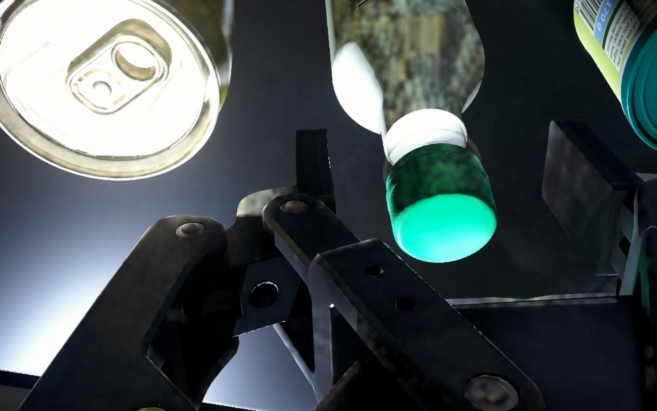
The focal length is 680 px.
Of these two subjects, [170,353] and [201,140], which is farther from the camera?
[201,140]

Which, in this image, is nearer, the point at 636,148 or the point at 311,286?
the point at 311,286

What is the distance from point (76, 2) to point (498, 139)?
0.255 metres

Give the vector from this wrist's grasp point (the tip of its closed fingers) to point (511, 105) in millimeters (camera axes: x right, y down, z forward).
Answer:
(64, -37, 166)

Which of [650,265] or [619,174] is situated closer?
[650,265]

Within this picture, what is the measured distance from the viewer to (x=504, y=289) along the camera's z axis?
44.1 centimetres

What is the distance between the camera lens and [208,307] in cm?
12.2

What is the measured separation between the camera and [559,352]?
9.2cm

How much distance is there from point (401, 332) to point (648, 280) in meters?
0.038

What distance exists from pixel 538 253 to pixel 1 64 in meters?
0.340

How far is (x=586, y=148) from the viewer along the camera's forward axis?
0.493 ft

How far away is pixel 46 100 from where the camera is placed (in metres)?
0.159

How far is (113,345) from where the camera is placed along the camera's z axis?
0.092 m

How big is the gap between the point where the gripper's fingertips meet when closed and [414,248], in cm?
2.6

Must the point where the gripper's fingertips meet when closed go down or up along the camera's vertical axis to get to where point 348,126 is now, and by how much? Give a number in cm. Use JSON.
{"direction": "up", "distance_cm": 2.7}

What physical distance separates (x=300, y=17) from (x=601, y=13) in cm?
12.6

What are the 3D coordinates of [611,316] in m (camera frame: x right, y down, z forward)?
(0.041, 0.016, 0.099)

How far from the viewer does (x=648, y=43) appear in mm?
242

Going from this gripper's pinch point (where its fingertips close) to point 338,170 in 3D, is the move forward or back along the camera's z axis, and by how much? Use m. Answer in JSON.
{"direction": "forward", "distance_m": 0.190}

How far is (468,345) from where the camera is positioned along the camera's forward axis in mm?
84

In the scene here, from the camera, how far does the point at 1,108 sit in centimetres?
15.9

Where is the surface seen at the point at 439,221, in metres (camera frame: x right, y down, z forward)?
(0.026, 0.004, 0.161)

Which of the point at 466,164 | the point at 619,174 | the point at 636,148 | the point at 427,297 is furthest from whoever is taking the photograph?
the point at 636,148

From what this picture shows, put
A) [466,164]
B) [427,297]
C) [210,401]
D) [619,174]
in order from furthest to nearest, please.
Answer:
[210,401] > [466,164] > [619,174] > [427,297]

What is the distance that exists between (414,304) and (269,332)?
0.378 m

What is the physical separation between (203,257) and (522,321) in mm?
51

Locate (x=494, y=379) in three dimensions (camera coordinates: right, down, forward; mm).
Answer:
(19, 20, 79)
